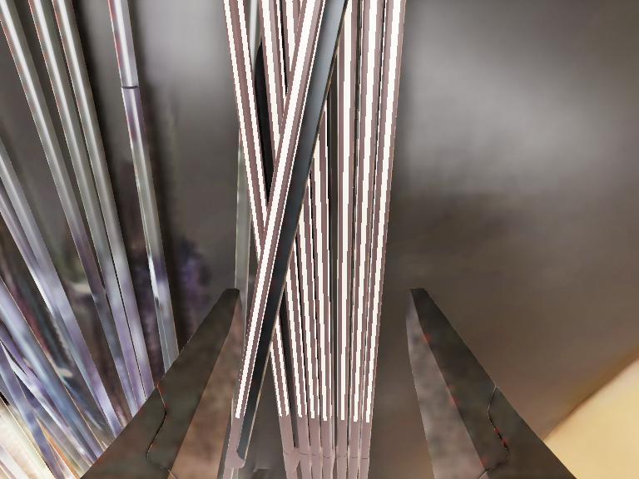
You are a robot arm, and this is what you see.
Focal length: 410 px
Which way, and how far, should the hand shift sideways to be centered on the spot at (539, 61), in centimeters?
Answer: Best guess: 5cm right.
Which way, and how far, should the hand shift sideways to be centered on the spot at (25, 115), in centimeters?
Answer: Best guess: 7cm left.
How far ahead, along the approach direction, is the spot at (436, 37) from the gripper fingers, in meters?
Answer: 0.02m ahead.
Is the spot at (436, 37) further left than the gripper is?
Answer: no
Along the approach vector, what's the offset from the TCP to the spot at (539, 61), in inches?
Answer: About 1in along the axis.
